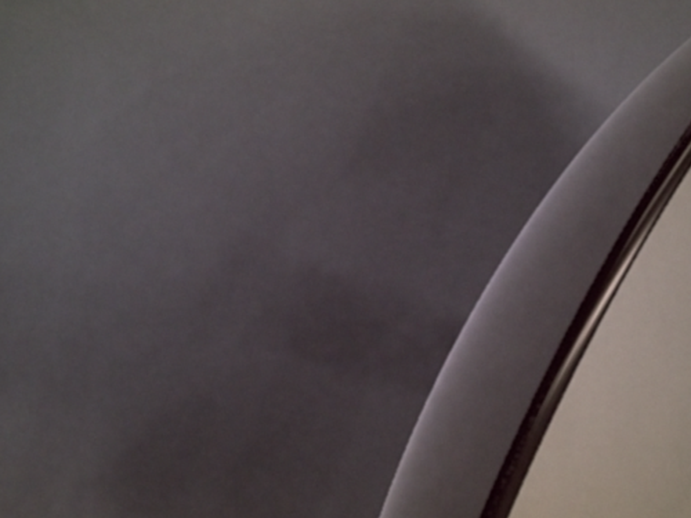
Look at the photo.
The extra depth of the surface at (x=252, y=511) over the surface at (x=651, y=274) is 4 centimetres.
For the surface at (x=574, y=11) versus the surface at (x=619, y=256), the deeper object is the surface at (x=574, y=11).
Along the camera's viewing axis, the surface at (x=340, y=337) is 17 centimetres out.
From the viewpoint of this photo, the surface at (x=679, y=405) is 14 centimetres away.
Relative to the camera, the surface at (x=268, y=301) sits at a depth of 16 centimetres.
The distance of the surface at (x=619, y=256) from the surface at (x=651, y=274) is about 6 centimetres.
